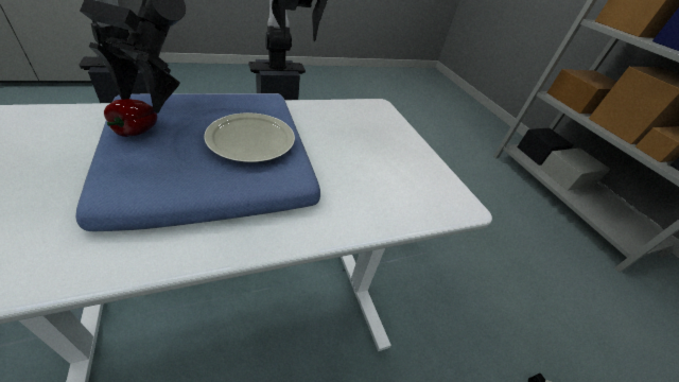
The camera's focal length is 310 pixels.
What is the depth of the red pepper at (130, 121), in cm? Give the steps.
Physical size ≈ 7.6 cm
Opposite edges: (129, 98), (132, 135)
Size in the image = √((132 - 129)² + (135 - 98)²) = 37 px
Depth = focal length × physical size / size in the image = 310 × 7.6 / 37 = 63.7 cm
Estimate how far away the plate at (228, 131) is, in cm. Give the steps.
Physical size ≈ 19.3 cm
Opposite edges: (205, 137), (294, 137)
Size in the image = 294 - 205 = 89 px
Depth = focal length × physical size / size in the image = 310 × 19.3 / 89 = 67.2 cm
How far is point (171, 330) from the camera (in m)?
1.11
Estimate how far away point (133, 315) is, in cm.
113.0
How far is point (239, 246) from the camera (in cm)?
55.7
